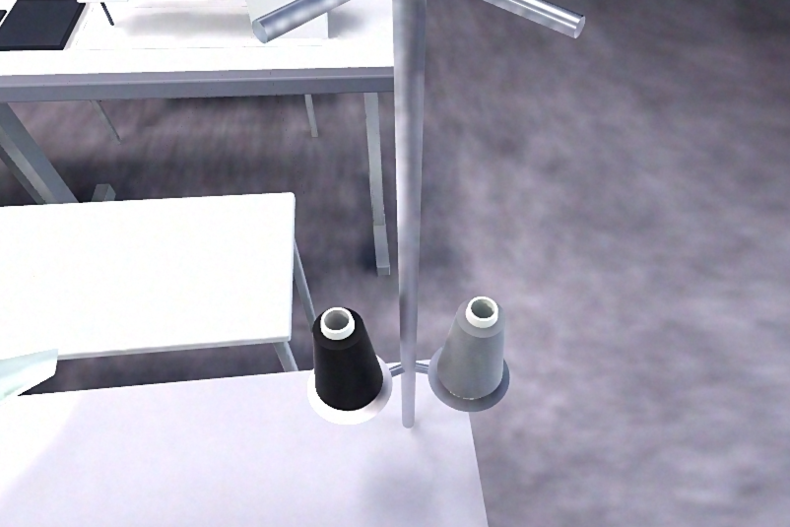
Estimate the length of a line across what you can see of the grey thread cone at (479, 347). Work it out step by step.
True size ~ 5.7 cm
Endpoints: (443, 346), (504, 349)
Size in pixels = sqrt((504 - 443)**2 + (349 - 346)**2) = 61 px
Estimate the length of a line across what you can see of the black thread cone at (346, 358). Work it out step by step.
True size ~ 5.7 cm
Endpoints: (314, 360), (377, 357)
Size in pixels = sqrt((377 - 314)**2 + (360 - 357)**2) = 63 px
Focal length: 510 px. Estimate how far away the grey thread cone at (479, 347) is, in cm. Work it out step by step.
Distance from the camera = focal length * true size / size in pixels = 510 * 5.7 / 61 = 47.7 cm
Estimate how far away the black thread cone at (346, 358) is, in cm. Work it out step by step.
Distance from the camera = focal length * true size / size in pixels = 510 * 5.7 / 63 = 46.1 cm
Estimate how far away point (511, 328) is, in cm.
164.9
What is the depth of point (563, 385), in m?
1.545
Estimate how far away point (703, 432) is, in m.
1.483
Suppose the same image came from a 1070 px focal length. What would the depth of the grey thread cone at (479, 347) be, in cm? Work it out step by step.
Distance from the camera = focal length * true size / size in pixels = 1070 * 5.7 / 61 = 100.0 cm
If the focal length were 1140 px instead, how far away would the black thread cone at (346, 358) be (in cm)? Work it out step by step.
Distance from the camera = focal length * true size / size in pixels = 1140 * 5.7 / 63 = 103.1 cm
